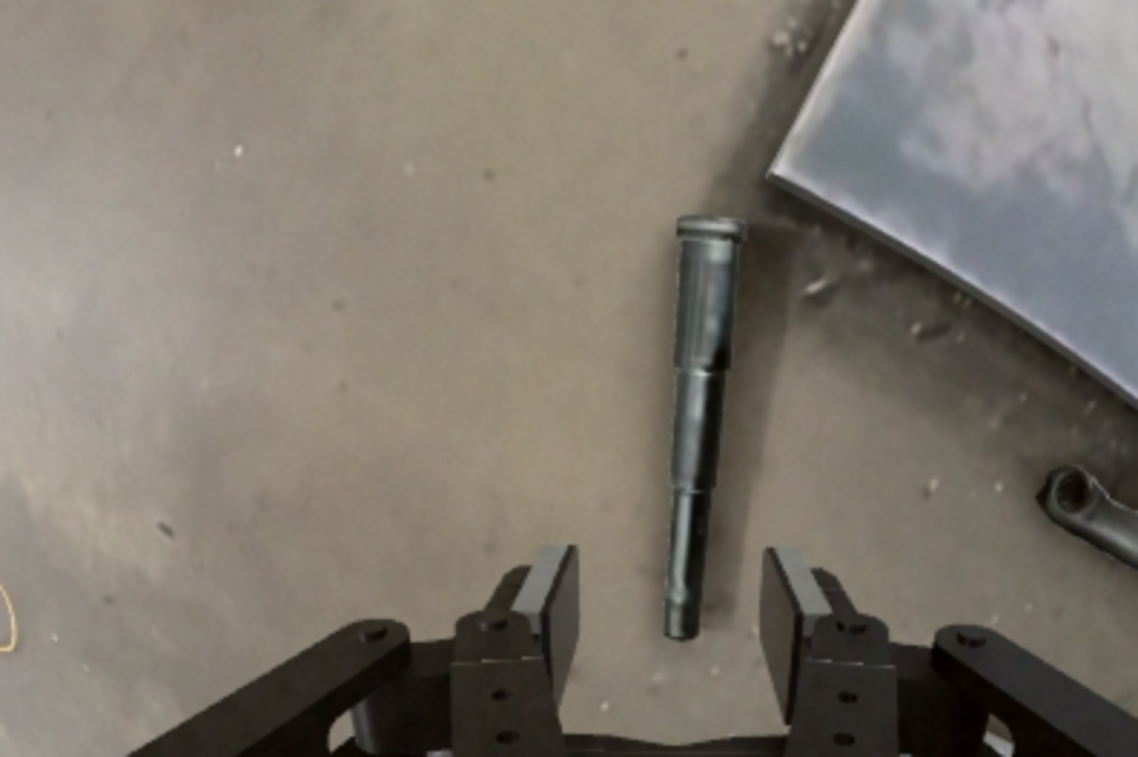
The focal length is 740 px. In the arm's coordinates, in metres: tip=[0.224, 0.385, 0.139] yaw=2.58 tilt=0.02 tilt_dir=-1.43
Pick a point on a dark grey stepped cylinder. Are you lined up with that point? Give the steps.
Dark grey stepped cylinder: pixel (703, 253)
Where the gripper would land: (672, 467)
Offset right in the picture ≈ 0.010 m
Offset up in the picture ≈ 0.077 m
Picture right, in the arm's axes = (cos(yaw), sin(yaw)) = (cos(2.58), sin(2.58)) = (-0.846, 0.533)
Picture up, in the arm's axes = (-sin(yaw), cos(yaw)) = (-0.533, -0.846)
Move = offset right * picture right + offset up * picture up = 0.010 * (-0.846, 0.533) + 0.077 * (-0.533, -0.846) = (-0.050, -0.060) m
New position = tip + move = (0.224, 0.385) + (-0.050, -0.060) = (0.174, 0.325) m
Length of the move = sqrt((-0.050)^2 + (-0.060)^2) = 0.078 m
Lined up (within 0.02 m)? 0.078 >= 0.02, so no
